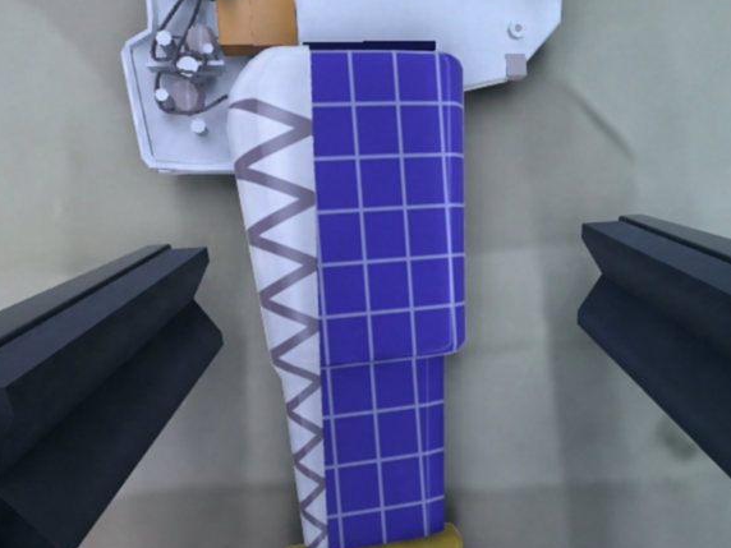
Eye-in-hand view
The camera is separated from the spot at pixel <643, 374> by 7.5 cm.
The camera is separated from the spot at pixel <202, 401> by 12.7 cm.
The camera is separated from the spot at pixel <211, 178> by 13.5 cm.
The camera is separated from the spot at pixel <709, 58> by 13.2 cm.
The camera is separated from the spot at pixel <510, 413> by 12.3 cm.
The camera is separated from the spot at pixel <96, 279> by 7.8 cm.
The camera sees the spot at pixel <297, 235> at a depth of 10.4 cm.
